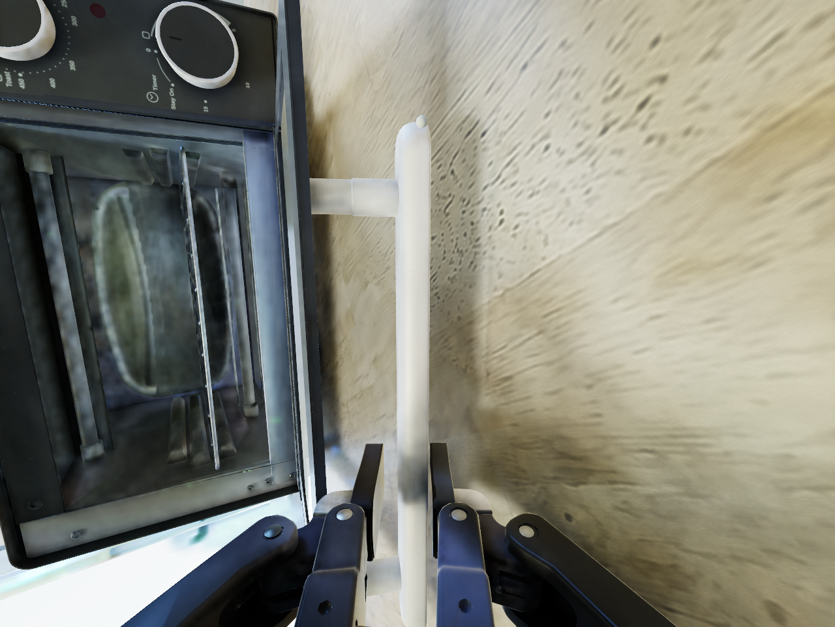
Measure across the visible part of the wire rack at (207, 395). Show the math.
True size ≈ 24.4 cm
Opposite edges: (179, 147), (217, 469)
Apparent size = √((217 − 179)² + (469 − 147)²) = 324 px
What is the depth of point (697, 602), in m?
0.08
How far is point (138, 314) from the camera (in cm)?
41.6
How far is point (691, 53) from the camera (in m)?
0.07
